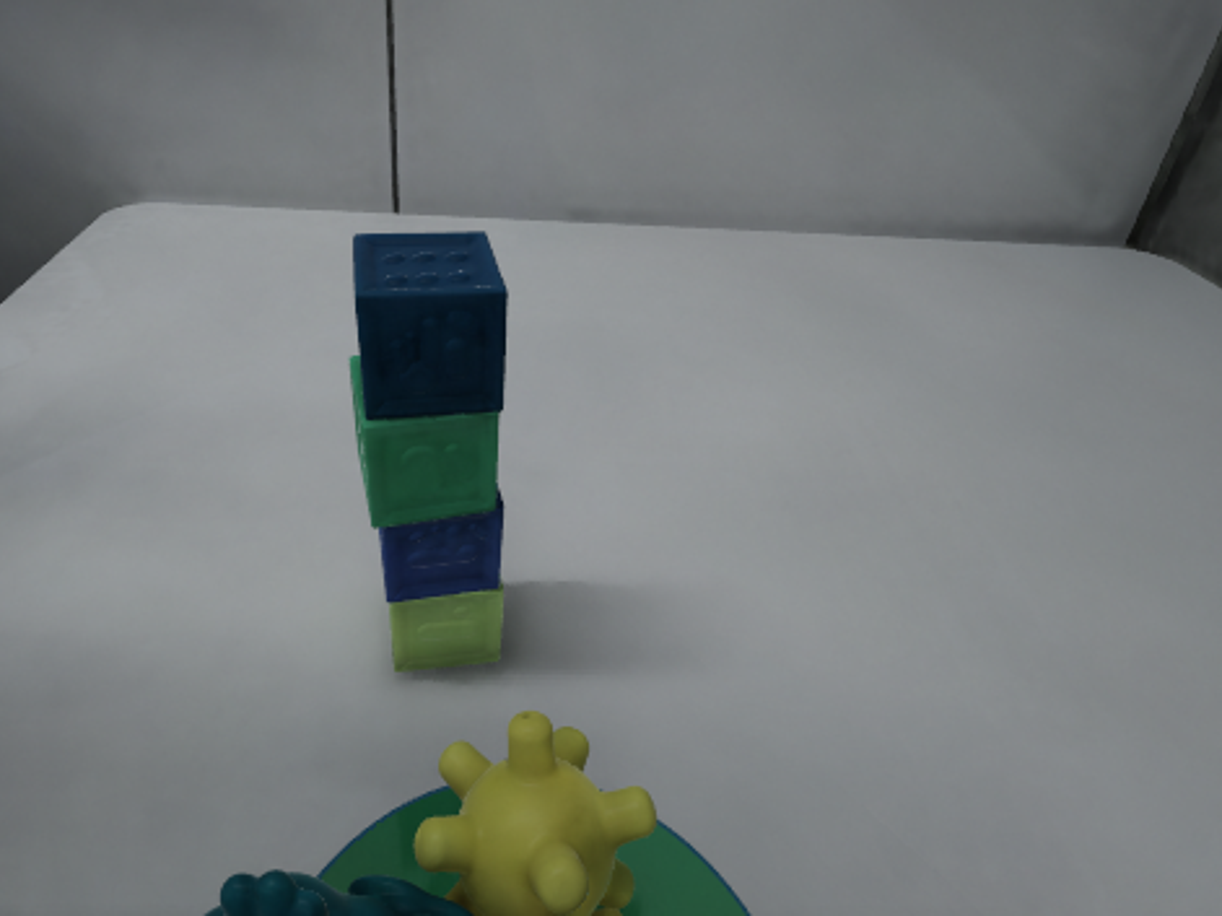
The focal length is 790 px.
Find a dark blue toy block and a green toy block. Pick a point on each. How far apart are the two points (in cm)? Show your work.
Dark blue toy block: pixel (444, 336), depth ~ 28.7 cm
Green toy block: pixel (424, 458), depth ~ 31.3 cm
Offset in the image plane ~ 4.8 cm
Depth offset = 31.3 - 28.7 = 2.6 cm
Total distance = sqrt(offset in the image plane**2 + depth offset**2) = sqrt(4.8**2 + 2.6**2) = 5.5 cm
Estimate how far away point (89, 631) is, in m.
0.41
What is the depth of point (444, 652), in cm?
39.4
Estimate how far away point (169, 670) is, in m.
0.39
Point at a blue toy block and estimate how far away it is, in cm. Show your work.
Pixel: (431, 564)
Edge pixels: (381, 556), (502, 539)
Size in the image = sqrt((502 - 381)**2 + (556 - 539)**2) = 122 px
Physical size ~ 5.4 cm
Distance from the camera = focal length * physical size / size in the image = 790 * 5.4 / 122 = 35.0 cm
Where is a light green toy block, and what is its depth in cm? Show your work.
Pixel: (476, 613)
Edge pixels: (392, 633), (502, 621)
Size in the image = sqrt((502 - 392)**2 + (633 - 621)**2) = 111 px
Physical size ~ 5.4 cm
Distance from the camera = focal length * physical size / size in the image = 790 * 5.4 / 111 = 38.4 cm
